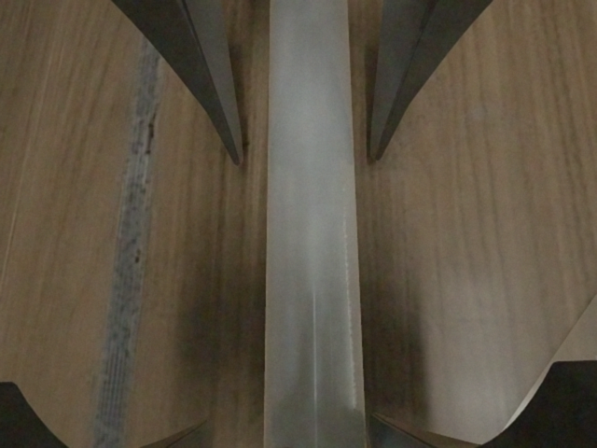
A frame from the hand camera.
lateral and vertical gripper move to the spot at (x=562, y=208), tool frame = 125 mm to the right, 74 mm up
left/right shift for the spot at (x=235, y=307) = 28 mm to the left
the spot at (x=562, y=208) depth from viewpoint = 165 mm
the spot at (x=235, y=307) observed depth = 191 mm
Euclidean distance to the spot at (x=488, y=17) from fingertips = 223 mm
